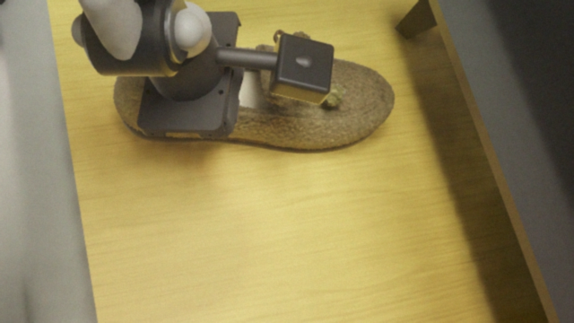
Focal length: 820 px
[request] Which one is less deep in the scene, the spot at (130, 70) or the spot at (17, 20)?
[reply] the spot at (130, 70)
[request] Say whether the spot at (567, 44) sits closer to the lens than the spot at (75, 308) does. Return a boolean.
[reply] true
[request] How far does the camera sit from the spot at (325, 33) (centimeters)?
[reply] 80.9 cm
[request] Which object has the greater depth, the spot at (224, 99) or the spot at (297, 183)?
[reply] the spot at (297, 183)
